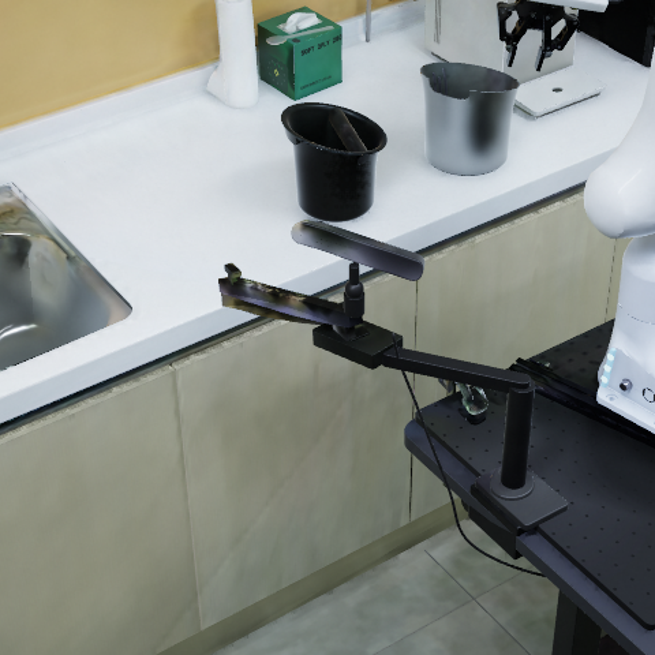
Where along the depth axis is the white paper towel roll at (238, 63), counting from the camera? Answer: Around 263 cm.
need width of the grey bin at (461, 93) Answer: Around 15 cm.
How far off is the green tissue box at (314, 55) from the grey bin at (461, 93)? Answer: Around 30 cm.
